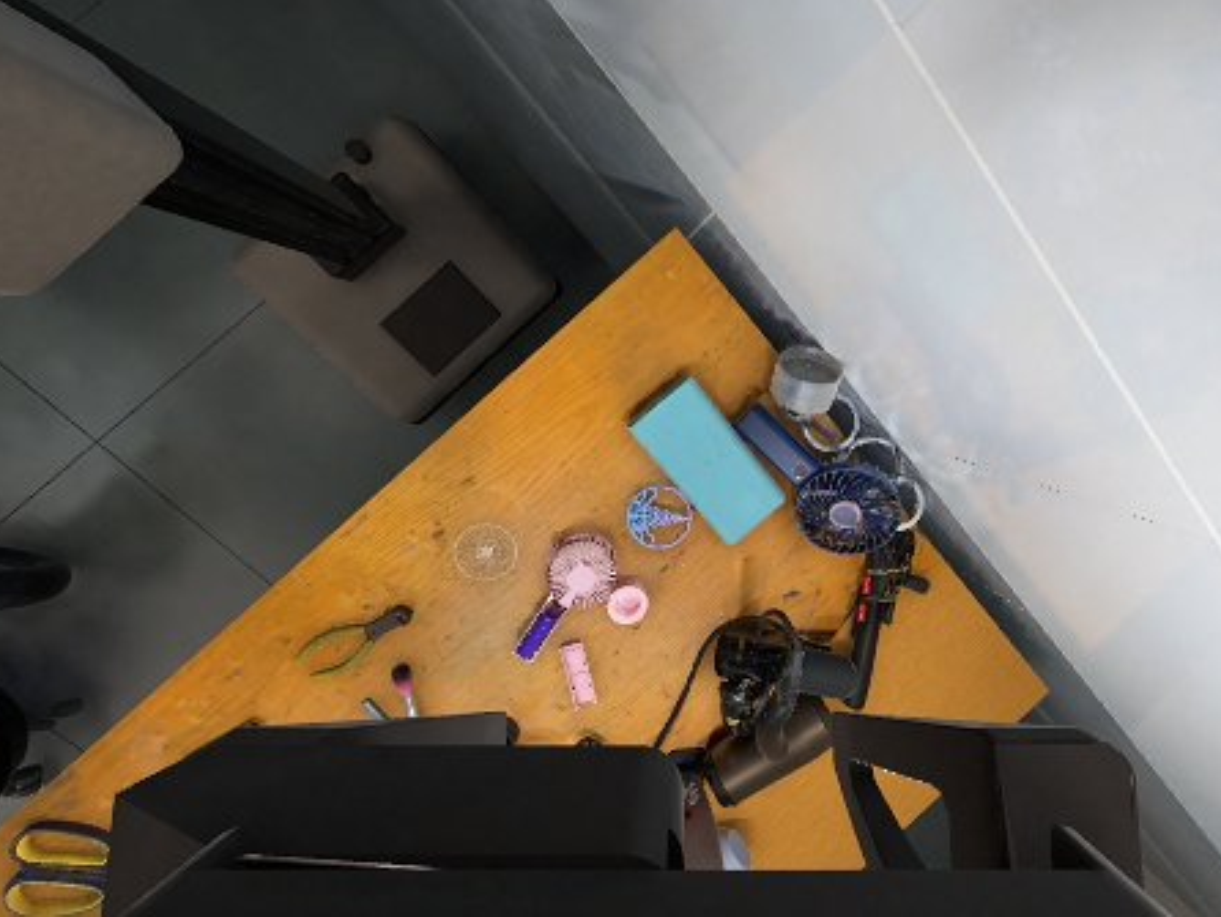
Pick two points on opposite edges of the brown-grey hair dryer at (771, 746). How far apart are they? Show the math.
Actual span ≈ 14.7 cm
Opposite edges: (725, 807), (811, 695)
Span in the image = √((811 - 725)² + (807 - 695)²) = 141 px
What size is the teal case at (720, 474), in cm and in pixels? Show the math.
Actual span ≈ 16.9 cm
Opposite edges: (657, 399), (760, 522)
Span in the image = √((760 - 657)² + (522 - 399)²) = 160 px
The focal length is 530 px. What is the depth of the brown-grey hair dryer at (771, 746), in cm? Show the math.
Depth = focal length · actual span / span in the image = 530 · 14.7 / 141 = 55.3 cm
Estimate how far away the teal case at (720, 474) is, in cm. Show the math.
Depth = focal length · actual span / span in the image = 530 · 16.9 / 160 = 56.0 cm
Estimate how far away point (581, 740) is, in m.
0.573
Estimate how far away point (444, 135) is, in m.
1.244
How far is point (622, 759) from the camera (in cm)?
7.1
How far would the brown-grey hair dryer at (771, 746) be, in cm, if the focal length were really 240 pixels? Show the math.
Depth = focal length · actual span / span in the image = 240 · 14.7 / 141 = 25.0 cm
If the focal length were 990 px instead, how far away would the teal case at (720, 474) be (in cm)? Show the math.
Depth = focal length · actual span / span in the image = 990 · 16.9 / 160 = 104.6 cm
